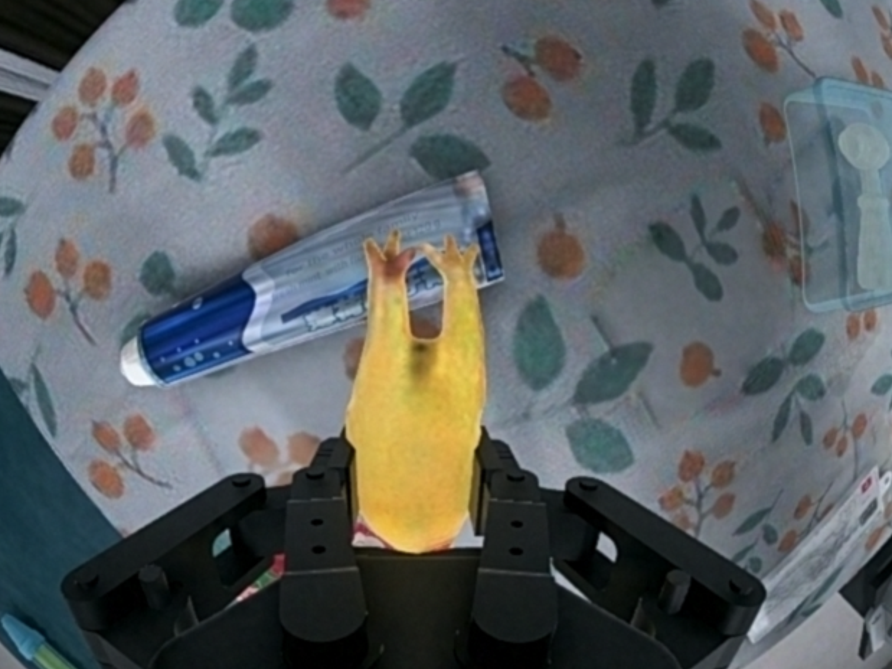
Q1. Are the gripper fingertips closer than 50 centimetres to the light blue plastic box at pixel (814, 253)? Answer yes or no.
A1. yes

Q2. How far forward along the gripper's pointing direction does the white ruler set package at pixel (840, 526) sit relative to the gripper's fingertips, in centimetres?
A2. 6.4 centimetres

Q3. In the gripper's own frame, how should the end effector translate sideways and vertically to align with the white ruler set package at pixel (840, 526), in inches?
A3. 14.1 inches to the right, 4.4 inches down

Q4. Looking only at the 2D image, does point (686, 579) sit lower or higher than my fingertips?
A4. lower

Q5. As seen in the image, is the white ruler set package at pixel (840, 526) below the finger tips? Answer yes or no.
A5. yes

